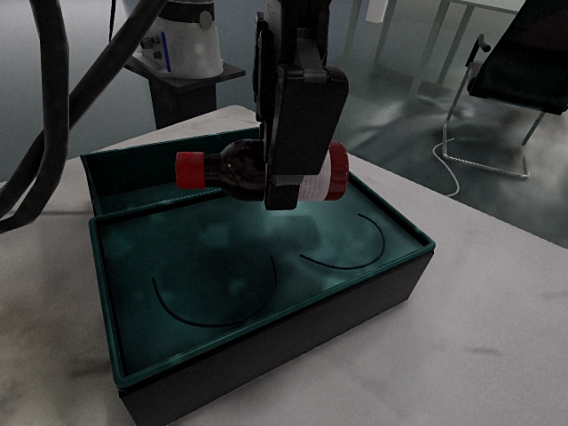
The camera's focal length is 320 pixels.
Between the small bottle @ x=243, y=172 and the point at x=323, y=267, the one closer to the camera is the small bottle @ x=243, y=172.
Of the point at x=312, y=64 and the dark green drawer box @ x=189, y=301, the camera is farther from the dark green drawer box @ x=189, y=301.
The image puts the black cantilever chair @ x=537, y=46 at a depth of 154.4 centimeters.
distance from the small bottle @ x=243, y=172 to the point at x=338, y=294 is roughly 10.5 centimeters
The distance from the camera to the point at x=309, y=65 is 13.2 centimeters.
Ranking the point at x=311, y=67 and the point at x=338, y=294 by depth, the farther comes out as the point at x=338, y=294.
